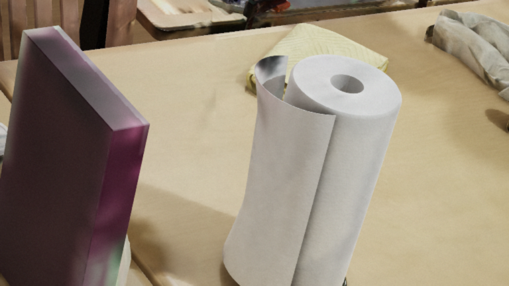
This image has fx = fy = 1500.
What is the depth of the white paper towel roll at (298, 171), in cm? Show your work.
True size ≈ 15.3 cm
Edge pixels: (249, 163), (375, 185)
Size in the image = sqrt((375 - 249)^2 + (185 - 163)^2) = 128 px
Depth = focal length * true size / size in the image = 1500 * 15.3 / 128 = 179.3 cm
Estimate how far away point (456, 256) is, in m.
2.027
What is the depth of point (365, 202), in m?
1.806
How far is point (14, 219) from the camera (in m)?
1.742
